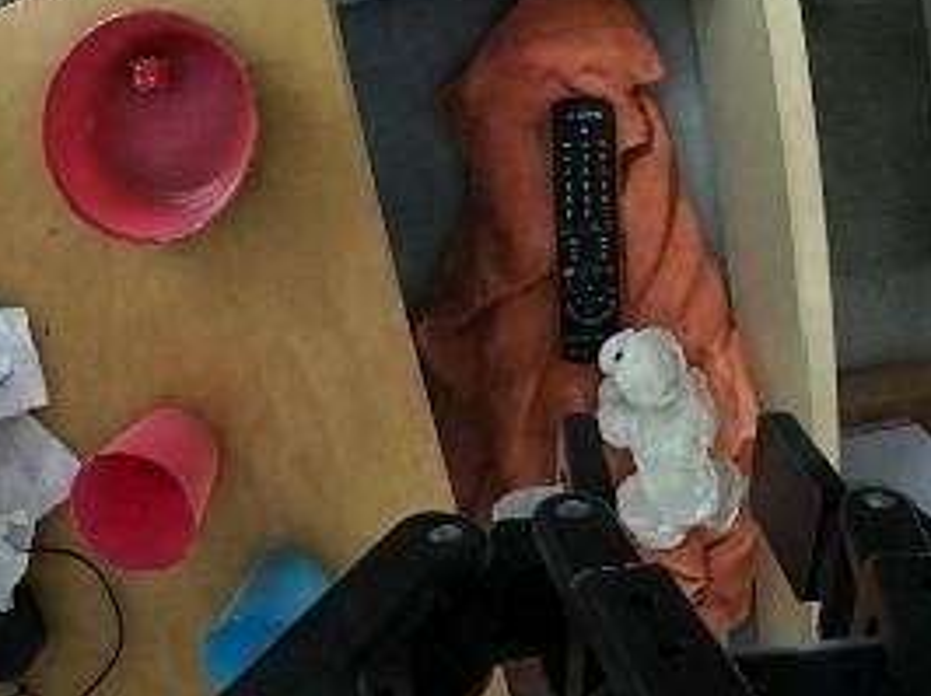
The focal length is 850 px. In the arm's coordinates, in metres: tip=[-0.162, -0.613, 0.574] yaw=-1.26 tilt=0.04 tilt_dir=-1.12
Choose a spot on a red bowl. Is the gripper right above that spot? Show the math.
Red bowl: at (131, 173)
Where the gripper would land: (524, 177)
Error right in the image ≈ -0.233 m
Error up in the image ≈ 0.036 m
Image right, in the arm's axes = (cos(yaw), sin(yaw)) = (cos(-1.26), sin(-1.26)) = (0.306, -0.952)
Image up, in the arm's axes = (-sin(yaw), cos(yaw)) = (0.952, 0.306)
Move = error right · image right + error up · image up = -0.233 · (0.306, -0.952) + 0.036 · (0.952, 0.306) = (-0.037, 0.233) m
Target = tip + move = (-0.162, -0.613) + (-0.037, 0.233) = (-0.199, -0.380) m
Length of the move = √((-0.037)² + 0.233²) = 0.236 m
Lined up (within 0.02 m)? 0.236 ≥ 0.02, so no
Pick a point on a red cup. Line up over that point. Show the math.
Red cup: at (117, 487)
Where the gripper would land: (524, 177)
Error right in the image ≈ -0.259 m
Error up in the image ≈ -0.146 m
Image right, in the arm's axes = (cos(yaw), sin(yaw)) = (cos(-1.26), sin(-1.26)) = (0.306, -0.952)
Image up, in the arm's axes = (-sin(yaw), cos(yaw)) = (0.952, 0.306)
Move = error right · image right + error up · image up = -0.259 · (0.306, -0.952) + (-0.146) · (0.952, 0.306) = (-0.218, 0.202) m
Target = tip + move = (-0.162, -0.613) + (-0.218, 0.202) = (-0.380, -0.411) m
Length of the move = √((-0.218)² + 0.202²) = 0.297 m
Lined up to begin with (within 0.02 m)? 0.297 ≥ 0.02, so no
